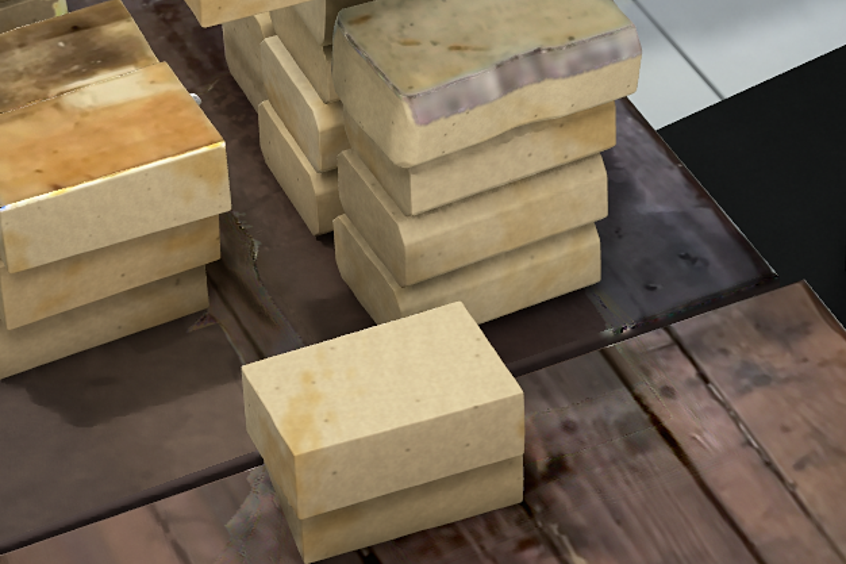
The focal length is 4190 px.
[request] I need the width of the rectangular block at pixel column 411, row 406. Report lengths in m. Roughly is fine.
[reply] 0.1 metres
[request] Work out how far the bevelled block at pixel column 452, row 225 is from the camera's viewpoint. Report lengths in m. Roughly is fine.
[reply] 2.4 metres
